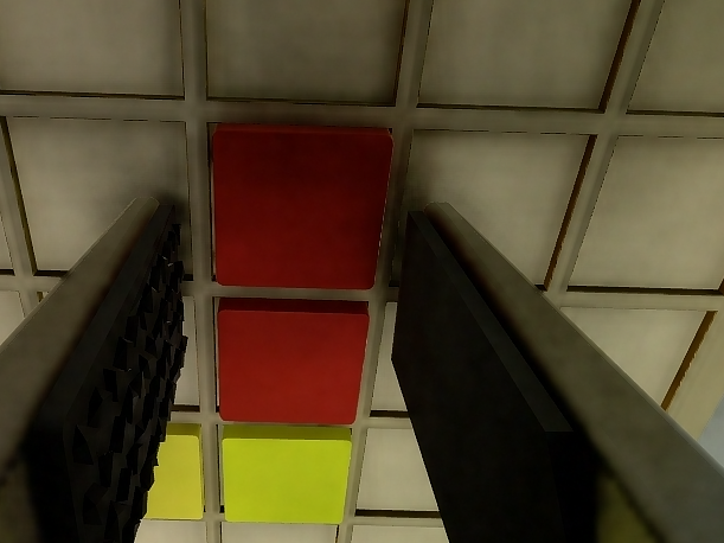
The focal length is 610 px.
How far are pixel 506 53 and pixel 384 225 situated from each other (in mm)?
29

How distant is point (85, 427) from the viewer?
1.63 inches

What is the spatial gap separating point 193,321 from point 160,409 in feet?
0.11

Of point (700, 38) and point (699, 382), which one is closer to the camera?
point (700, 38)

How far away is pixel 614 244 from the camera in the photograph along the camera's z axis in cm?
10.6

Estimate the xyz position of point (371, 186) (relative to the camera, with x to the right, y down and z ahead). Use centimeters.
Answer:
(0.1, -1.2, 9.0)

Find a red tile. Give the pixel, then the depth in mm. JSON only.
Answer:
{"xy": [298, 208], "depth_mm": 90}

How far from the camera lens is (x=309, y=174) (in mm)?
88

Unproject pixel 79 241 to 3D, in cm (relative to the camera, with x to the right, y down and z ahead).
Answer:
(-4.6, -0.5, 9.4)

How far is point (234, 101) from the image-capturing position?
0.09m

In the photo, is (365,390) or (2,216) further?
(365,390)

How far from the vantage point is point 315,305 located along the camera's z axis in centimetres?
10.2

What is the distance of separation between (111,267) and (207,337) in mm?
46

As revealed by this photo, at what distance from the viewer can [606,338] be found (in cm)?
11.6

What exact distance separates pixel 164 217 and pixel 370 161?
30 mm

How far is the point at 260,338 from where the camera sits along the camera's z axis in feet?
0.33

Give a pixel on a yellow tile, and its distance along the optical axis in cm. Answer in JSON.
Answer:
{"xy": [275, 465], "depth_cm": 11.8}

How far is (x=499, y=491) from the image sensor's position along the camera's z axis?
5.1cm

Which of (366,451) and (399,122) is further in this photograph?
(366,451)
